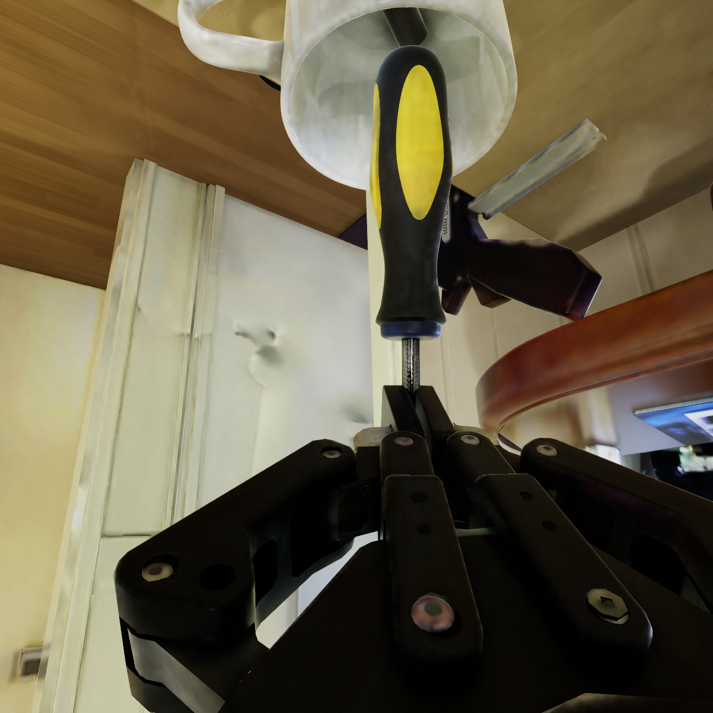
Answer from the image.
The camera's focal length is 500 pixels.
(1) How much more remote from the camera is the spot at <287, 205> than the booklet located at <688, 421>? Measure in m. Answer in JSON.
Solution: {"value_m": 1.450}
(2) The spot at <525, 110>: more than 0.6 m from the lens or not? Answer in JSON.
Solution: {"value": false}
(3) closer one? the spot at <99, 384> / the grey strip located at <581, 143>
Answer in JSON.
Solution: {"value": "grey strip located at <581, 143>"}
